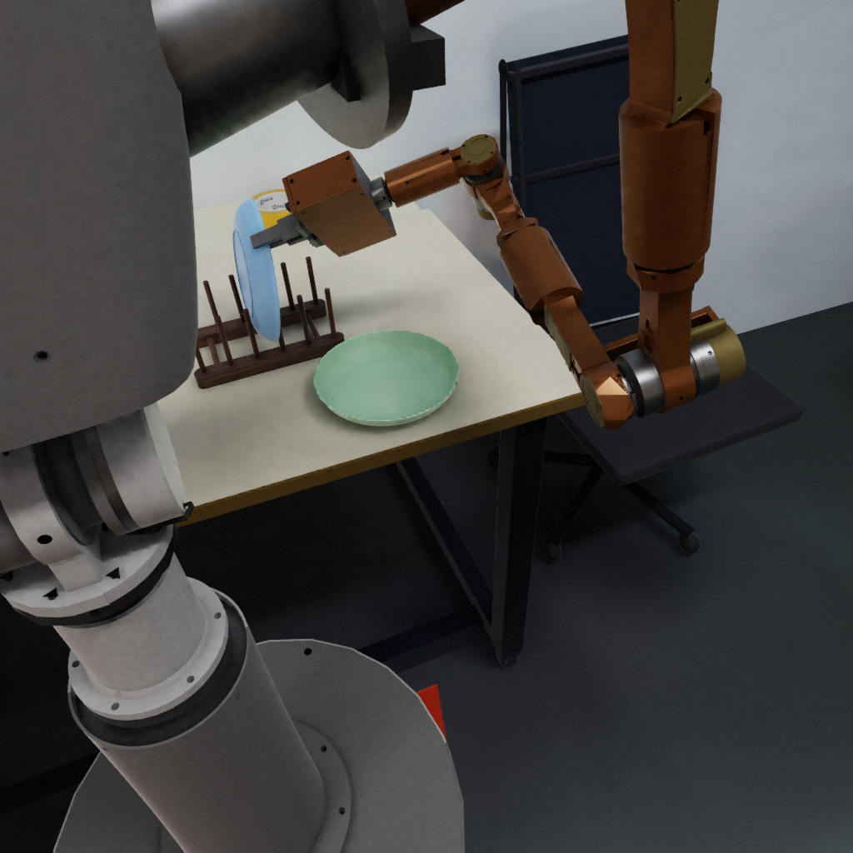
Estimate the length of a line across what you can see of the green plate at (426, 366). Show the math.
True span ~ 19.5 cm
Edge pixels: (313, 377), (458, 377)
Span in pixels = 458 - 313 = 145 px
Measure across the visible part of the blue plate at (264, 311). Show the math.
True span ~ 17.9 cm
Edge pixels: (244, 201), (267, 339)
Span in pixels = sqrt((267 - 244)**2 + (339 - 201)**2) = 140 px
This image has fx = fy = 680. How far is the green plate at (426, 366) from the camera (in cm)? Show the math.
Distance from the camera = focal length * true span / span in pixels = 680 * 19.5 / 145 = 91.4 cm
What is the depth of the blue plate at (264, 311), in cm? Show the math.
Distance from the camera = focal length * true span / span in pixels = 680 * 17.9 / 140 = 86.9 cm
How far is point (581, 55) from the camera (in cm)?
126.0
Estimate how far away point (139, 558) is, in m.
0.478
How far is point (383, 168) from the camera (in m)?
1.447
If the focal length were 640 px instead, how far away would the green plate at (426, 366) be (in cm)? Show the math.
Distance from the camera = focal length * true span / span in pixels = 640 * 19.5 / 145 = 86.1 cm
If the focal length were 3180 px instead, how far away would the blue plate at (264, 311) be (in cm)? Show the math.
Distance from the camera = focal length * true span / span in pixels = 3180 * 17.9 / 140 = 406.6 cm
